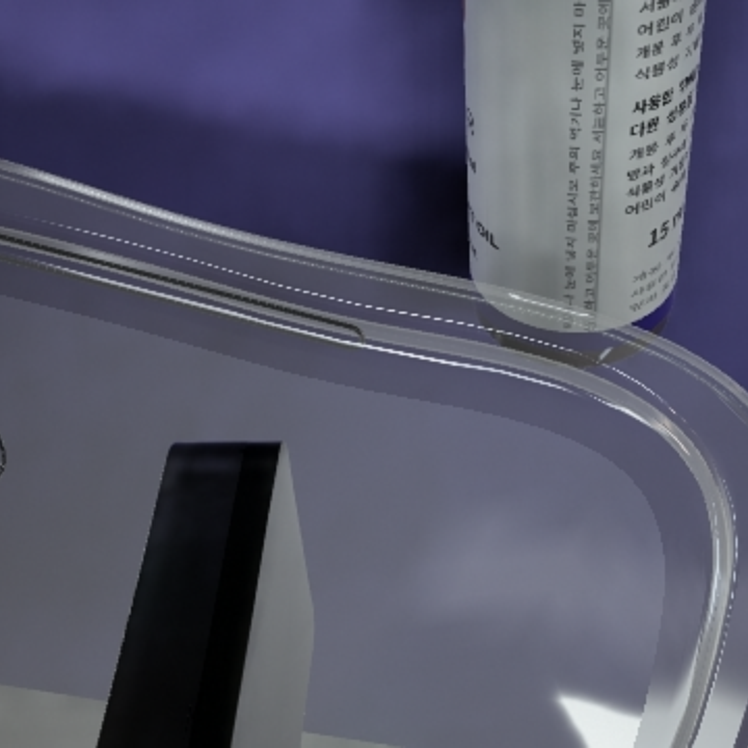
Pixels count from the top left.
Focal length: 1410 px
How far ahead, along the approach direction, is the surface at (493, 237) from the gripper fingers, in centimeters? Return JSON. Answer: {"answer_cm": 5}
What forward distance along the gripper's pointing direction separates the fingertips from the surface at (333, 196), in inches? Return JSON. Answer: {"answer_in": 3}
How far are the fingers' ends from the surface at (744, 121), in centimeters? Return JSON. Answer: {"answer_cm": 8}
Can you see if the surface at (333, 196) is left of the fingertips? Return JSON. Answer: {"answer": true}
